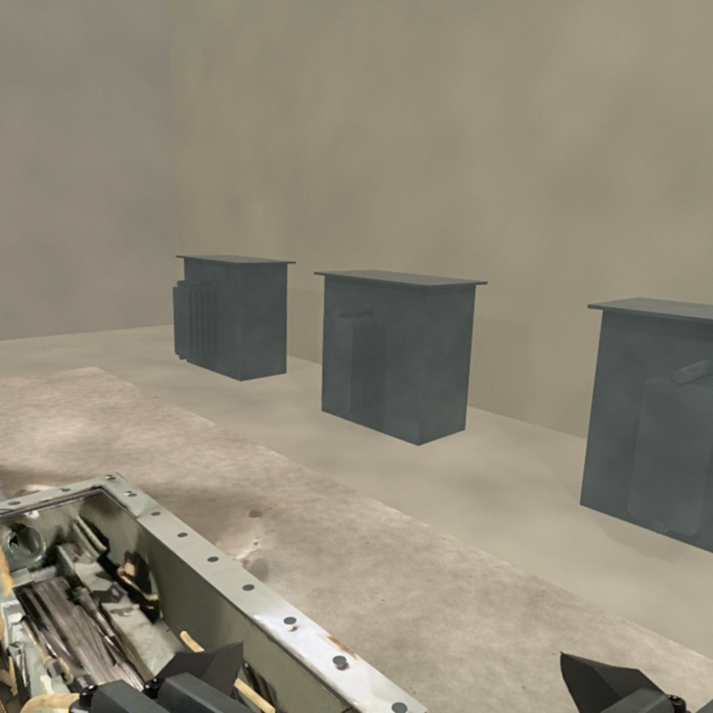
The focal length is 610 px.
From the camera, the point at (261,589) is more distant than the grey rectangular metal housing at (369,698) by sixteen centimetres.
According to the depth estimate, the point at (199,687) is thirteen centimetres from the camera.
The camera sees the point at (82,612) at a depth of seventy-nine centimetres.
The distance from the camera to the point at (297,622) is sixty-seven centimetres.
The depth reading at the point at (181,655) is seventeen centimetres.
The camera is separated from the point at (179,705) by twelve centimetres.
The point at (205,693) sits twelve centimetres from the camera.
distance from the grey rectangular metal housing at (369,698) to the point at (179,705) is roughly fifty centimetres
